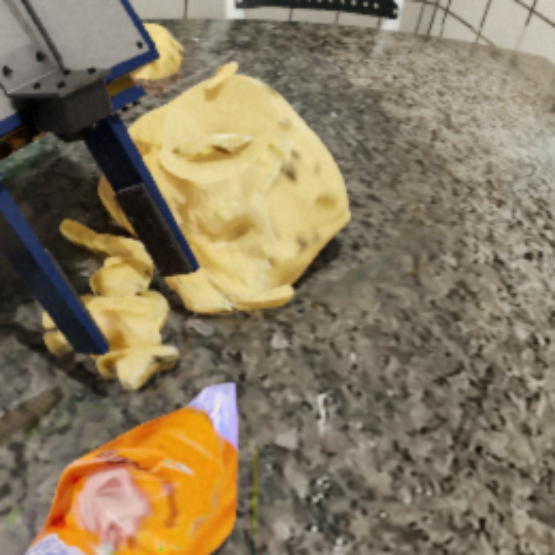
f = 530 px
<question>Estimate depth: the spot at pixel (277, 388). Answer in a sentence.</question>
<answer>Measured from the camera, the spot at pixel (277, 388) is 27.1 cm away.</answer>
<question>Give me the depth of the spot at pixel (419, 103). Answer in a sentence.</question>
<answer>The depth of the spot at pixel (419, 103) is 55.0 cm.</answer>
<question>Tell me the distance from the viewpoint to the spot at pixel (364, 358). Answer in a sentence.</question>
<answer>The photo places the spot at pixel (364, 358) at a depth of 29.8 cm.</answer>
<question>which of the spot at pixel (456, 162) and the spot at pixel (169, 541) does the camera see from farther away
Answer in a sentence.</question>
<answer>Between the spot at pixel (456, 162) and the spot at pixel (169, 541), the more distant from the lens is the spot at pixel (456, 162).</answer>
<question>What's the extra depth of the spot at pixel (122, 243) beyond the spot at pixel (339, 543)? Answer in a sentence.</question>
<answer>Behind the spot at pixel (339, 543), at a greater camera distance, sits the spot at pixel (122, 243), by 7.5 cm.</answer>
